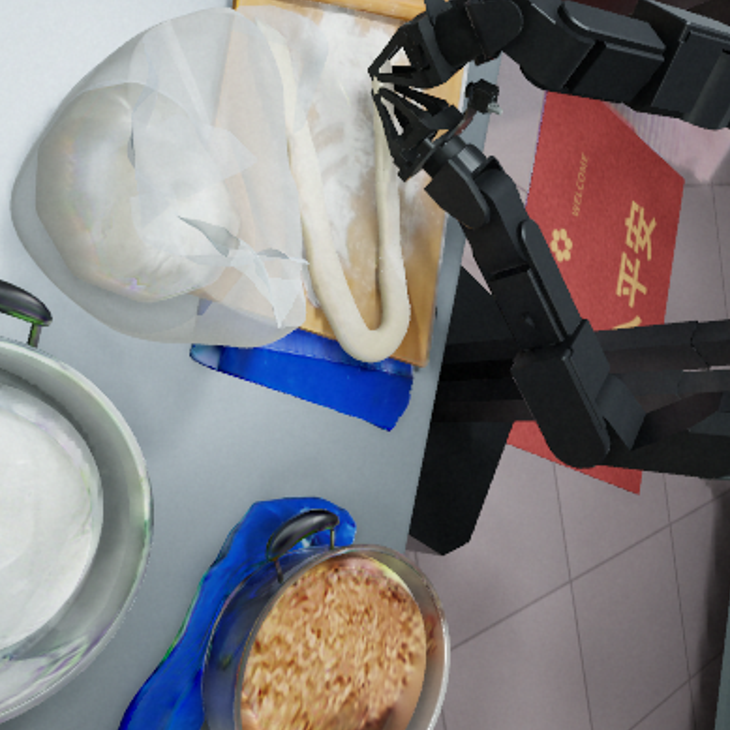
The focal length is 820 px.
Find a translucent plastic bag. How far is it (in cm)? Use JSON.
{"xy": [182, 220], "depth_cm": 67.1}
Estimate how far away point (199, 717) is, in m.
0.840
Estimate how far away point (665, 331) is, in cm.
136.3
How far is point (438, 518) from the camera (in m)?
1.826
